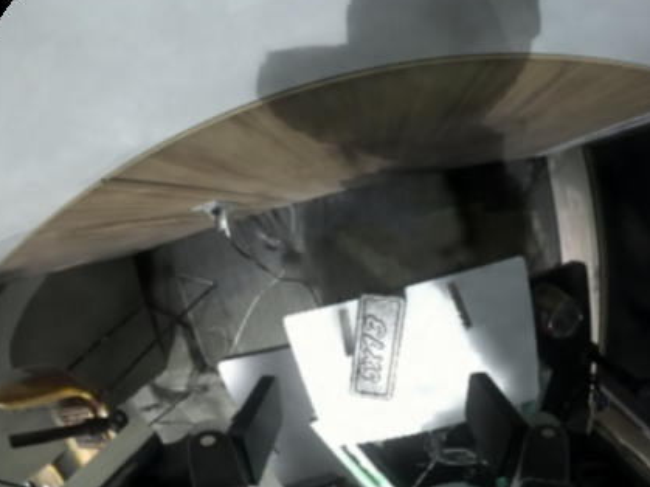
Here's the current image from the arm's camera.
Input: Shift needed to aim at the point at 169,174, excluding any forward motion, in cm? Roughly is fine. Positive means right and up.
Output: [-27, 14]
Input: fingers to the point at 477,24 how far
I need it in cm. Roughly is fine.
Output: 24
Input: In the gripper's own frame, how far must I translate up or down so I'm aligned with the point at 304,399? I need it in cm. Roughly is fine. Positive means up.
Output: -20
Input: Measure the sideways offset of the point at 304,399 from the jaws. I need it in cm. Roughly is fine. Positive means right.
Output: -9
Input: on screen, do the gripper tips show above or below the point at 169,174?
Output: below
